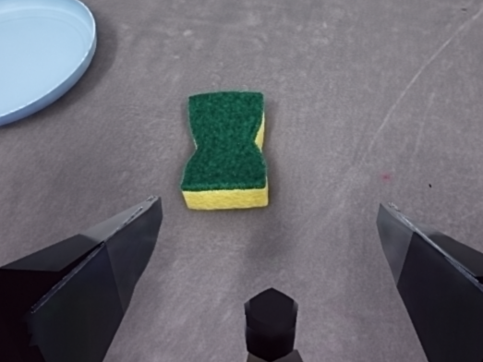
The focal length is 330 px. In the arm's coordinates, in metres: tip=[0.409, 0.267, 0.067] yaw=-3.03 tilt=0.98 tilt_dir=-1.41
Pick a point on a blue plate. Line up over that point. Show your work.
Blue plate: at (27, 42)
Spot straight below the gripper: (280, 273)
Gap right in the image ~ -0.280 m
Gap up in the image ~ 0.253 m
Image right, in the arm's axes = (cos(yaw), sin(yaw)) = (cos(-3.03), sin(-3.03)) = (-0.994, -0.111)
Image up, in the arm's axes = (-sin(yaw), cos(yaw)) = (0.111, -0.994)
Move = gap right * image right + gap up * image up = -0.280 * (-0.994, -0.111) + 0.253 * (0.111, -0.994) = (0.306, -0.220) m
Goal = tip + move = (0.409, 0.267) + (0.306, -0.220) = (0.715, 0.047) m
Length of the move = sqrt(0.306**2 + (-0.220)**2) = 0.377 m
Lined up already (within 0.02 m)? 0.377 >= 0.02, so no
